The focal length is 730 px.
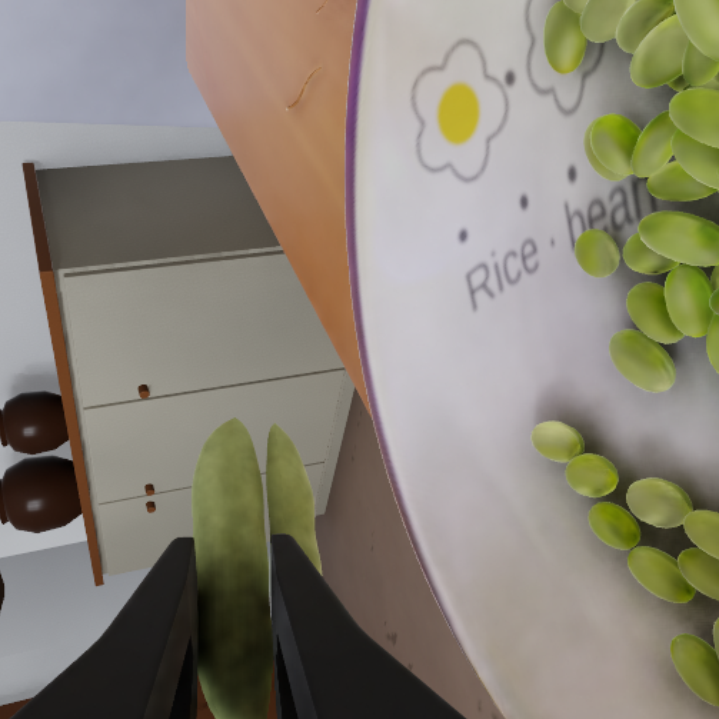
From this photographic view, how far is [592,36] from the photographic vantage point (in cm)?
14.6

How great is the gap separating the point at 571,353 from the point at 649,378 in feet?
0.096

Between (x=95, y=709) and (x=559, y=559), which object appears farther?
(x=559, y=559)

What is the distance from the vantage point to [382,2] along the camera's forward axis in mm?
175

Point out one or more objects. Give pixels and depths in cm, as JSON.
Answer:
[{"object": "green pod", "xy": [227, 601], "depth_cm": 11.1}, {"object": "green bean", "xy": [642, 495], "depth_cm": 14.3}]

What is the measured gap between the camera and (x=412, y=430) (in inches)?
7.50

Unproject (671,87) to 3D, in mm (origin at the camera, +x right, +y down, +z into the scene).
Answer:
(52, -46, 138)

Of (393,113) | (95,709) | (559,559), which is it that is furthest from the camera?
(393,113)

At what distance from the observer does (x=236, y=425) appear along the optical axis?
0.428ft

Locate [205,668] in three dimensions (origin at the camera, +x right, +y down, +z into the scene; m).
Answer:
(-0.024, 0.047, 0.106)

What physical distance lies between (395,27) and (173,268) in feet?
5.156

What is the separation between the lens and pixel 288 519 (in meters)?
0.123

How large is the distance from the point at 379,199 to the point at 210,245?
5.270ft

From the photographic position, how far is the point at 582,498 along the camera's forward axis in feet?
0.540

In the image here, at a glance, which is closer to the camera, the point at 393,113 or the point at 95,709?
the point at 95,709

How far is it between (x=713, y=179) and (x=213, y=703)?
106 millimetres

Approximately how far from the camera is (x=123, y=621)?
7.7 centimetres

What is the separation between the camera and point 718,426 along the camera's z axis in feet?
0.445
